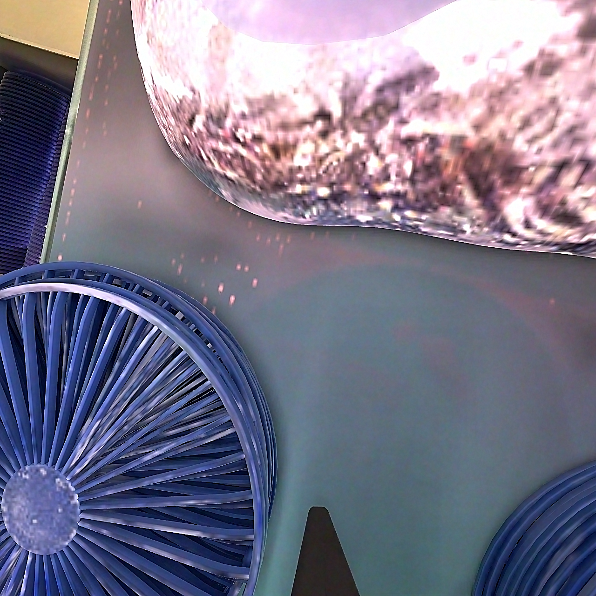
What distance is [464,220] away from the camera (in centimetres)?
12.4

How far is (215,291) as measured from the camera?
16.9 centimetres

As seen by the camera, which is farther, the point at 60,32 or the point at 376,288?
the point at 60,32

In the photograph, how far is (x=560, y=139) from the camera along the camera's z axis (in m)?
0.101

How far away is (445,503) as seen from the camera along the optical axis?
151mm

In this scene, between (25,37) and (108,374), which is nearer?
(108,374)

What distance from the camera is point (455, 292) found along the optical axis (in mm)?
152

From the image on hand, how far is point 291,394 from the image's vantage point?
0.162m

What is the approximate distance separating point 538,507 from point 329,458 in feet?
0.249

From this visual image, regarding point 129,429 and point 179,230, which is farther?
point 179,230

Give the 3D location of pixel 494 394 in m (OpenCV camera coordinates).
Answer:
(0.075, 0.037, 0.149)

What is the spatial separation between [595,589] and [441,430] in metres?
0.059

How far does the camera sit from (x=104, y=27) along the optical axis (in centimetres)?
18.0

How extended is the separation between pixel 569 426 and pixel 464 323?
53 mm

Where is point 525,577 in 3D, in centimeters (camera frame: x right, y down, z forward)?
(7.4, 9.0, 12.6)

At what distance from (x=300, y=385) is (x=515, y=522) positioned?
0.307 ft

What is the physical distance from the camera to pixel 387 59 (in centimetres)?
10.4
